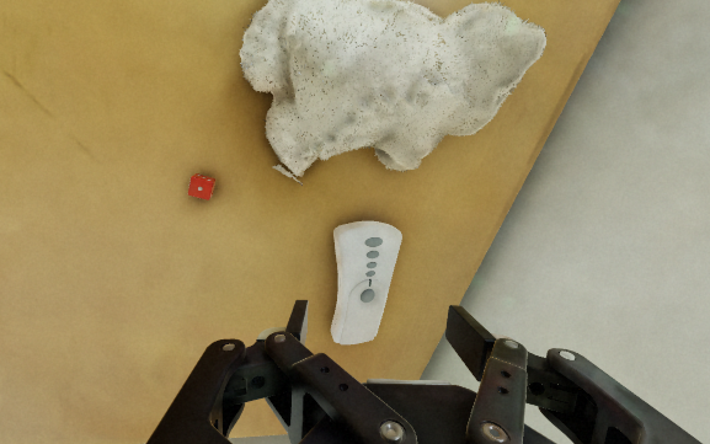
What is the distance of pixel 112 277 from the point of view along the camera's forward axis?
0.194 m

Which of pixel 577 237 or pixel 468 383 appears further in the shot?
pixel 468 383

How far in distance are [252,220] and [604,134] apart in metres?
0.342

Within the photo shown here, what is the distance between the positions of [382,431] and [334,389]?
18 mm

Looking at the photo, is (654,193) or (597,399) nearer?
(597,399)

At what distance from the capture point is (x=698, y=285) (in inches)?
7.71

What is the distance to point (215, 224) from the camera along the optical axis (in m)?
0.206

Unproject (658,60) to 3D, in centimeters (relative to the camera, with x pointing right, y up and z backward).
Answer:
(26.4, 14.0, -24.5)

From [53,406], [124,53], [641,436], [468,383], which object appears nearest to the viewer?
[641,436]

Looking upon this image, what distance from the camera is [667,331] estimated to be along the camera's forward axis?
20.3cm

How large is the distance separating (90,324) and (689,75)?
52.3cm

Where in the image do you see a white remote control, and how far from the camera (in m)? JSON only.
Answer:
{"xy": [380, 246], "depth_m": 0.229}

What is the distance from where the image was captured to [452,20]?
155 mm

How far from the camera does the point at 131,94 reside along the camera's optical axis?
0.164 meters

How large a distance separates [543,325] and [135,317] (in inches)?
15.14

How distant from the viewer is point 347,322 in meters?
0.244

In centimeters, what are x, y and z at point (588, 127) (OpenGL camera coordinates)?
(23.7, 9.6, -28.1)

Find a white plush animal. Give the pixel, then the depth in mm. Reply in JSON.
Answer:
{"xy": [405, 99], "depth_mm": 149}

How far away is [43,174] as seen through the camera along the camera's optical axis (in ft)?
0.529
